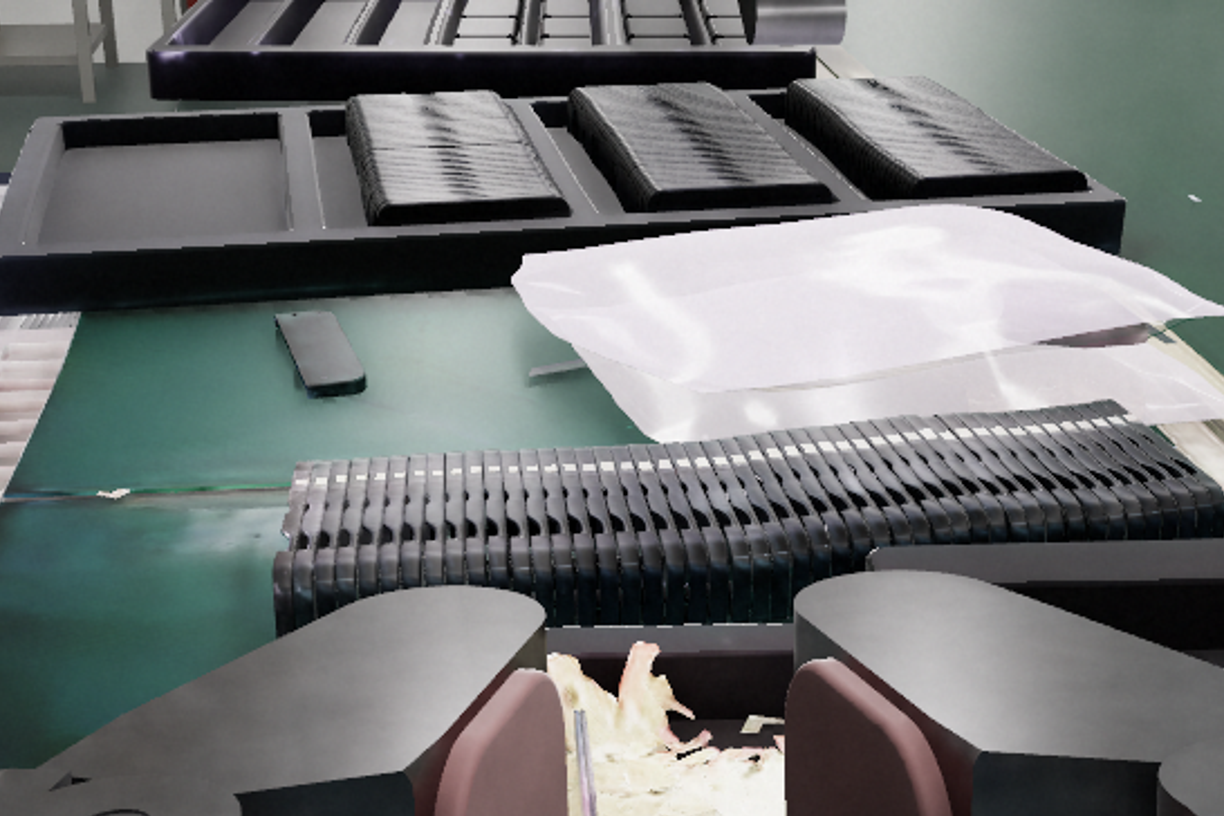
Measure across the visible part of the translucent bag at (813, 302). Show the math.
Physical span: about 19.4 cm
Edges: (554, 334), (1140, 264)
Span in the image = sqrt((1140 - 554)^2 + (334 - 264)^2) = 590 px
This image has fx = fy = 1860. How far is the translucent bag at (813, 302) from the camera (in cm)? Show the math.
Depth = focal length * physical span / span in the image = 1860 * 19.4 / 590 = 61.2 cm
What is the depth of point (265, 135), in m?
0.879
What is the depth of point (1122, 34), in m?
1.201
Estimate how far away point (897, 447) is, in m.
0.513
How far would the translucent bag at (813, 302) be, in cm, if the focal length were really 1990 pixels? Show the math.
Depth = focal length * physical span / span in the image = 1990 * 19.4 / 590 = 65.4 cm
